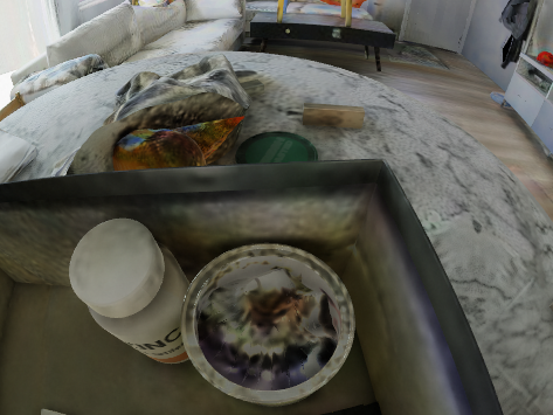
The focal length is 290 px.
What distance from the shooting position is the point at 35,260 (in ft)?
0.543

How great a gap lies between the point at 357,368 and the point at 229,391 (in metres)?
0.094

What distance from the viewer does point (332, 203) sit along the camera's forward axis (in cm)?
14.2

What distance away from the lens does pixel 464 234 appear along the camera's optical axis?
0.759ft

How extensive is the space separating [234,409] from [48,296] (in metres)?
0.178

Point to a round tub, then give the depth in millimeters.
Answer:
(267, 355), 143 millimeters

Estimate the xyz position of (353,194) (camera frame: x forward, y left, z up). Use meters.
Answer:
(0.138, -0.038, 0.006)

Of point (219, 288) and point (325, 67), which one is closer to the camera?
point (219, 288)

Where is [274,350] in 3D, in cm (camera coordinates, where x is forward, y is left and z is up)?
(13.8, 0.3, -7.5)

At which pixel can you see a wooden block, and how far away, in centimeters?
[338, 112], 32.7 centimeters

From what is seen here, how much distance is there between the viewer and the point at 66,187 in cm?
11.9

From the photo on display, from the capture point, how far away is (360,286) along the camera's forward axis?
16.7 cm

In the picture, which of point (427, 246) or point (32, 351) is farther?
point (32, 351)

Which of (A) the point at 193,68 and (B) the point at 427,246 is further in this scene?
(A) the point at 193,68

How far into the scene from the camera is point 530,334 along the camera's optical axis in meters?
0.157

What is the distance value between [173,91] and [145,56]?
175.2 cm

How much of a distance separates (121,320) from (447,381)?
13.5 centimetres

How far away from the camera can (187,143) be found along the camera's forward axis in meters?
0.216

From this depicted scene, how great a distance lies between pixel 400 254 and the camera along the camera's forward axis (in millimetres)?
114
